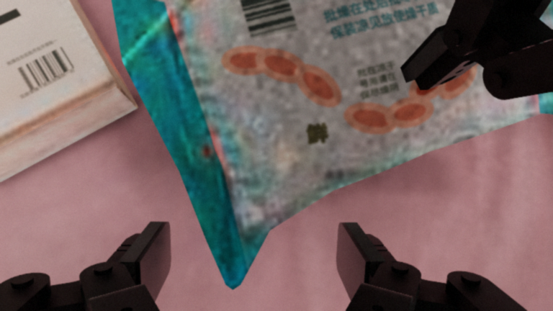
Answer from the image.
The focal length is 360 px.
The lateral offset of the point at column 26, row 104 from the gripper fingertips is 0.134 m to the left.
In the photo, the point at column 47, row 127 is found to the left of the gripper.
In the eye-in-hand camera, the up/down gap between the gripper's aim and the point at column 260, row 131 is 0.045 m up.
